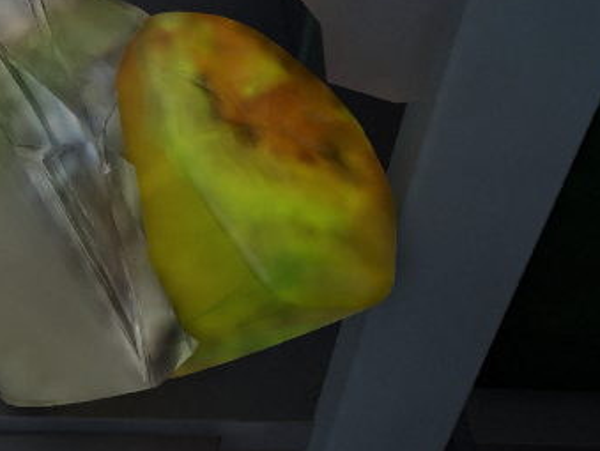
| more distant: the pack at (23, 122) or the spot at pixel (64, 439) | spot at pixel (64, 439) |
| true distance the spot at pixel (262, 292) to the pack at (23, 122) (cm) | 10.7 |
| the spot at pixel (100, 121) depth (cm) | 33.8 |
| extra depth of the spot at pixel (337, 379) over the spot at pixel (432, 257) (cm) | 5.7 |
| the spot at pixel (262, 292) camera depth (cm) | 31.1 |
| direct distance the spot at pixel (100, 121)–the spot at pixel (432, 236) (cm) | 13.1 |
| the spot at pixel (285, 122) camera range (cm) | 32.7 |
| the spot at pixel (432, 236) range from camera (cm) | 35.5 |
